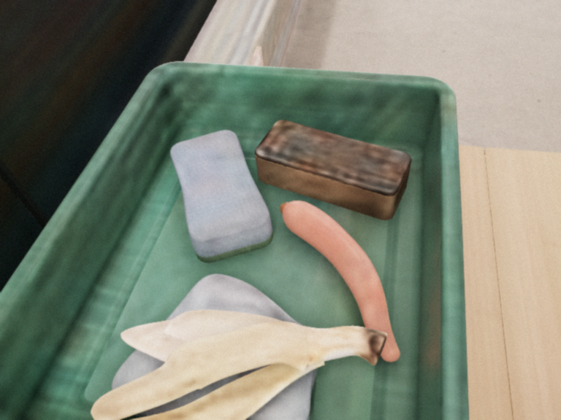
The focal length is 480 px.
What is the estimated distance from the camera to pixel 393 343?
30.2 cm

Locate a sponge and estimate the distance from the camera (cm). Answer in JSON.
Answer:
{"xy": [237, 226], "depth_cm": 35.2}

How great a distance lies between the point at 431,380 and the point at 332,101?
0.249m

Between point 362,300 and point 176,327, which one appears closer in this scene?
point 176,327

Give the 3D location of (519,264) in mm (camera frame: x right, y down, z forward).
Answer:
(179, 41, 357)

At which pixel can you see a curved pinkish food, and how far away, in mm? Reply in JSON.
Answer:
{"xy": [373, 316], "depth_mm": 313}

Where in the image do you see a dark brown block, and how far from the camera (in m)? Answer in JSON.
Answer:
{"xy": [314, 159], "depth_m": 0.387}

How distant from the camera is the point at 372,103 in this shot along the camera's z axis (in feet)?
1.349

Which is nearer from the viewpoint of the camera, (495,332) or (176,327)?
(176,327)

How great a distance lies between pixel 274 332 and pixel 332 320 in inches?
2.49

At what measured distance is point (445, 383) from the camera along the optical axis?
9.12 inches

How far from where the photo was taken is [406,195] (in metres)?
0.400

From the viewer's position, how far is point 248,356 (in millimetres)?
271

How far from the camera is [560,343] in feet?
1.035

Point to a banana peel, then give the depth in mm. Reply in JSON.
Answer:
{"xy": [210, 343], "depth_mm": 279}

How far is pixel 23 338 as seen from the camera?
288 millimetres

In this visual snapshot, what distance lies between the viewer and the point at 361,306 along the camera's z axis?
12.73 inches

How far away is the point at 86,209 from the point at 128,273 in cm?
6.1

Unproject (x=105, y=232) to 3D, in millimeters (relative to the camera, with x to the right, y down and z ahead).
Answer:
(-133, 17, 362)

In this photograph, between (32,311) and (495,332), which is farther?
(495,332)

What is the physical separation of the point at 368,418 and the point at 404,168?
0.613 ft
